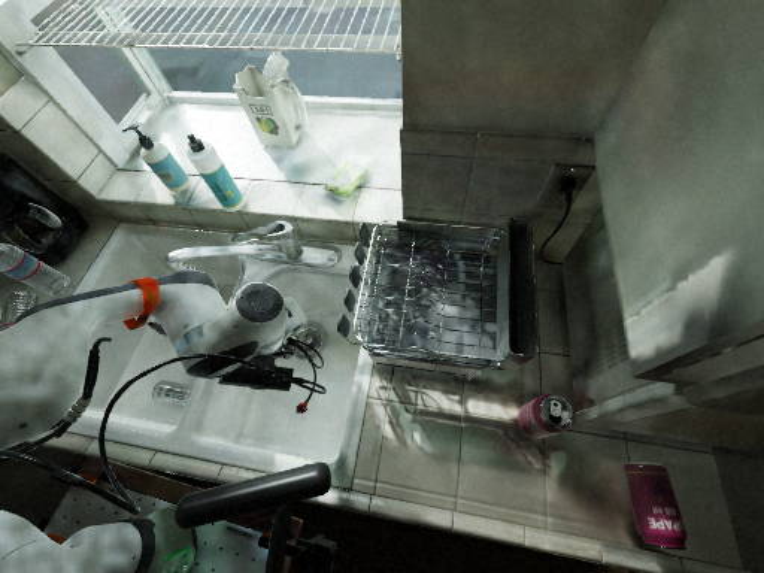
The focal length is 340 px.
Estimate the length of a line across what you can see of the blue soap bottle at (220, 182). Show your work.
True size ≈ 16.8 cm
Endpoints: (200, 152), (238, 208)
Size in the image = √((238 - 200)² + (208 - 152)²) = 68 px
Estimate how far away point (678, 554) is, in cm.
58.3
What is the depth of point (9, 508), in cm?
93.2
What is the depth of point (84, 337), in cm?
39.5
